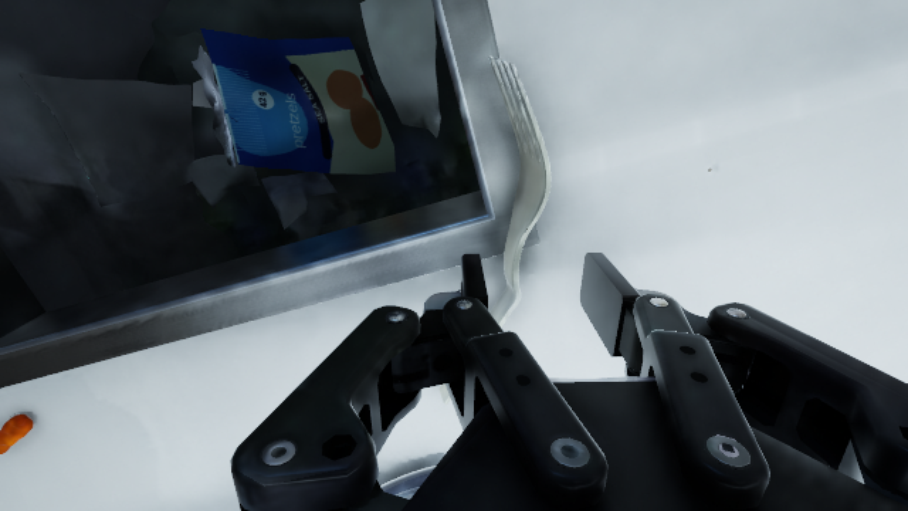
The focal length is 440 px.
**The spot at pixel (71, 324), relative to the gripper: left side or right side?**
left

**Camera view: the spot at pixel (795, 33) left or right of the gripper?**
right

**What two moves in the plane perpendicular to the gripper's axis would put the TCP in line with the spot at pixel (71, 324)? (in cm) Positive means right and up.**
-20.9, -3.8

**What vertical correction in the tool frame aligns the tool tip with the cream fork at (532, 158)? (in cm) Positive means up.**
4.3

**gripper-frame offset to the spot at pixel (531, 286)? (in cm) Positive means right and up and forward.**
0.6, -1.6, 2.3

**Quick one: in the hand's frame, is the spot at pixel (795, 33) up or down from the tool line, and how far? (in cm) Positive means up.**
8.6

